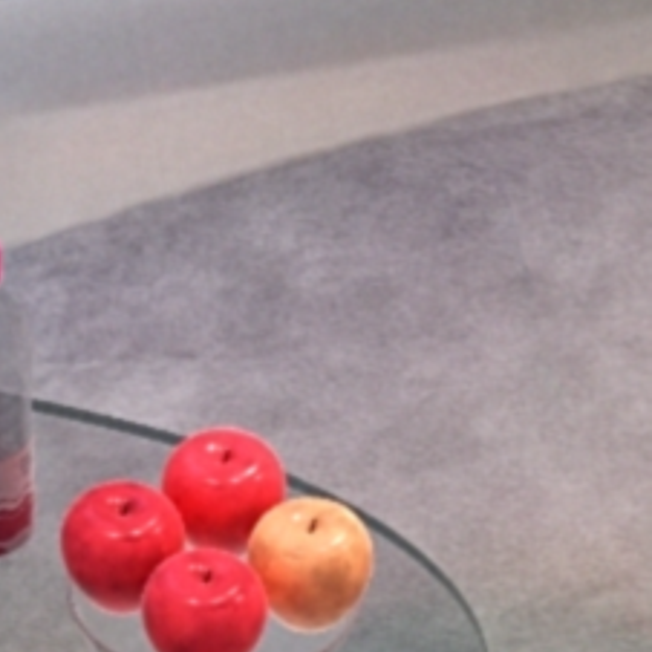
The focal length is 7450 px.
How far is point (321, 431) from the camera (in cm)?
497.8
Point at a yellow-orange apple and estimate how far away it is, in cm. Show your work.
Position in the image: (324, 569)
Endpoints: (287, 501), (340, 621)
Size in the image = √((340 − 287)² + (621 − 501)²) = 131 px
Real size ≈ 7.3 cm
Depth = focal length × real size / size in the image = 7450 × 7.3 / 131 = 415.2 cm
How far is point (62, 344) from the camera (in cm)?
506.4
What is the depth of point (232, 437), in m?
4.25
